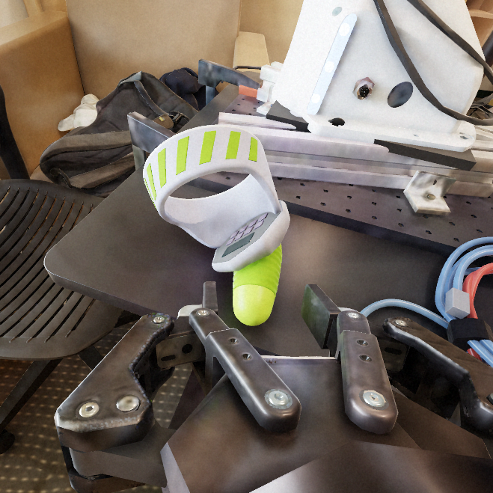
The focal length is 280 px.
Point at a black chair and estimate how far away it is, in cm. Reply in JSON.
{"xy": [31, 282], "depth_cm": 57.1}
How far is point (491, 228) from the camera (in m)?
0.28
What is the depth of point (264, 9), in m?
1.04
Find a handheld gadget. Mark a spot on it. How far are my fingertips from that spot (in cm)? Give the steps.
Where the fingertips would meet: pixel (258, 294), depth ≈ 17.2 cm
Handheld gadget: pixel (243, 245), depth ≈ 19.2 cm
Ahead = object depth - fingertip depth = 19.2 - 17.2 = 2.0 cm
Right of the fingertips ≈ -0.8 cm
Down from the fingertips ≈ -3.3 cm
Distance = sqrt(ahead^2 + right^2 + down^2) = sqrt(2.0^2 + (-0.8)^2 + (-3.3)^2) = 3.9 cm
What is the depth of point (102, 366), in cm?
8.7
